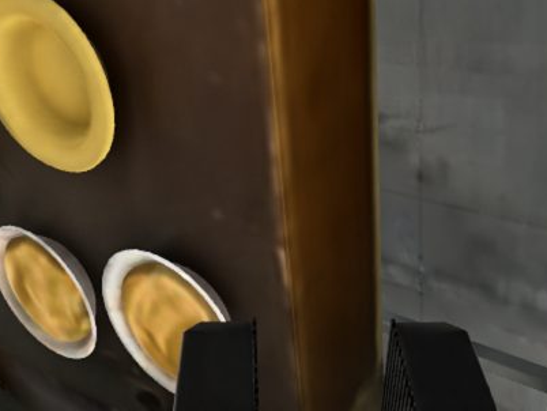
Seen from the wrist camera, the mold at [64, 302] is offset from the fingertips by ninety-three millimetres to the left.
Counting only the direction the gripper points, the mold at [64, 302] is ahead of the jaw tips by one hundred ninety-three millimetres.
The along-axis distance from the fingertips to the spot at [310, 70] works out to one hundred fifty-nine millimetres.
